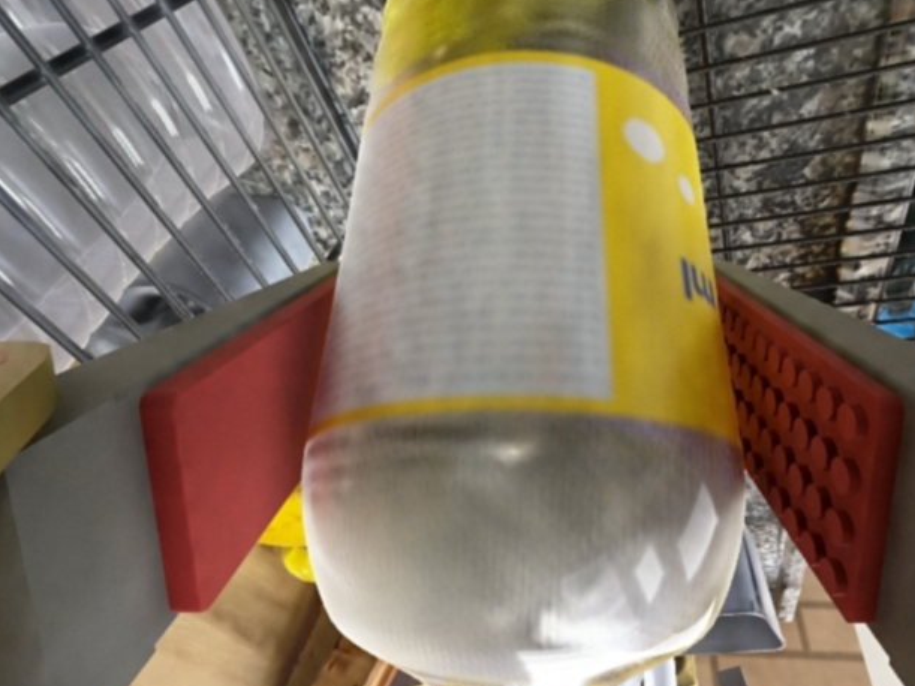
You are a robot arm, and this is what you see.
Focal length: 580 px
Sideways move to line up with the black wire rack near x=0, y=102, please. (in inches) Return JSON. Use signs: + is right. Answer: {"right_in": -6.8}
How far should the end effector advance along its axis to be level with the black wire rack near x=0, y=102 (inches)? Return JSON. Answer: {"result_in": 3.6}
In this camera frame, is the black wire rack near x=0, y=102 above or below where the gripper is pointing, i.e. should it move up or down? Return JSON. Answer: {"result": "up"}
